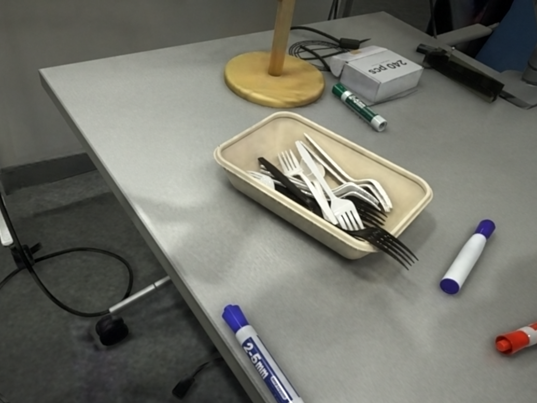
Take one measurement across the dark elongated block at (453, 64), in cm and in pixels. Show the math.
Real size ≈ 14.7 cm
Edges: (427, 50), (500, 91)
Size in pixels = √((500 - 427)² + (91 - 50)²) = 84 px
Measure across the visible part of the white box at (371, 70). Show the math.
Real size ≈ 13.0 cm
Edges: (339, 54), (407, 89)
Size in pixels = √((407 - 339)² + (89 - 54)²) = 76 px
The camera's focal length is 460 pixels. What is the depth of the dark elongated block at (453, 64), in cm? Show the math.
Depth = focal length · real size / size in pixels = 460 · 14.7 / 84 = 80.5 cm
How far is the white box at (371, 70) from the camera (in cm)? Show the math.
Depth = focal length · real size / size in pixels = 460 · 13.0 / 76 = 78.7 cm
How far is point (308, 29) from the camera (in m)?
0.871
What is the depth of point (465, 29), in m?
1.205
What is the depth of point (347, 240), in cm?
44.6
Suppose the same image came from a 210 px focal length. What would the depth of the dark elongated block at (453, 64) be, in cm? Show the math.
Depth = focal length · real size / size in pixels = 210 · 14.7 / 84 = 36.8 cm
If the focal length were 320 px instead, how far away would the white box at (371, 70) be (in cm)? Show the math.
Depth = focal length · real size / size in pixels = 320 · 13.0 / 76 = 54.7 cm
